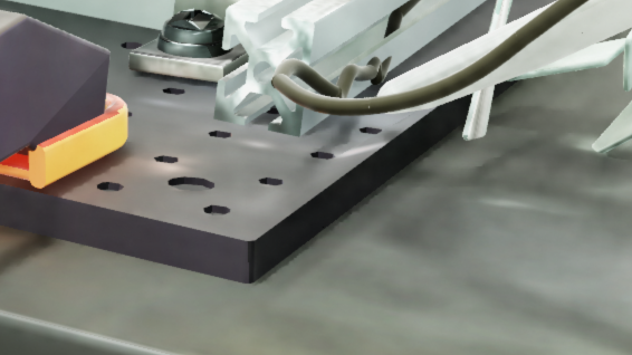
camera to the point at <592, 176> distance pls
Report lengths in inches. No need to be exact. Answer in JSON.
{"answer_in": 23}
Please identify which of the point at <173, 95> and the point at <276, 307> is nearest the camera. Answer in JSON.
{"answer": "point at <276, 307>"}
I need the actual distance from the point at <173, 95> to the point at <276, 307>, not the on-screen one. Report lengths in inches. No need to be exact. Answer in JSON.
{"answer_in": 4}
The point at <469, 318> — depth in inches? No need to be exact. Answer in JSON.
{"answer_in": 20}
